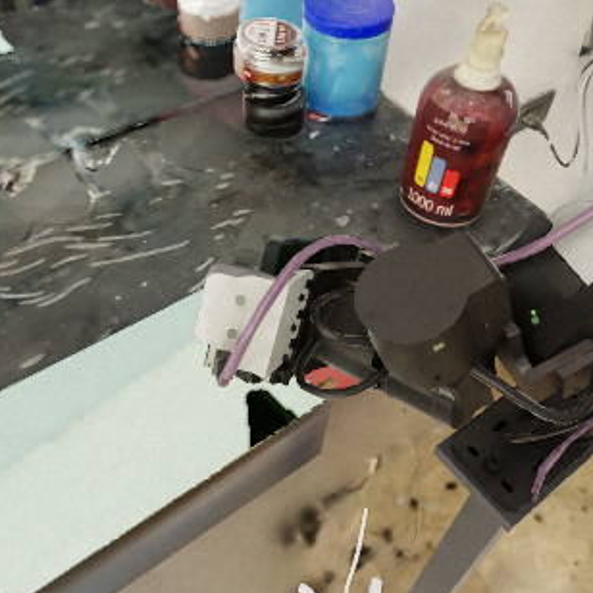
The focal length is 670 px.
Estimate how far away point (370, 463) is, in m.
1.64
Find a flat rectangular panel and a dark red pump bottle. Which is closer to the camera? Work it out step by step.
Flat rectangular panel: pixel (99, 480), depth ≈ 50.7 cm
Dark red pump bottle: pixel (436, 164), depth ≈ 67.2 cm
Depths: 50.7 < 67.2
Answer: flat rectangular panel
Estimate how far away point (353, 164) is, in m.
0.79
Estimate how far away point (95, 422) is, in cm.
53.9
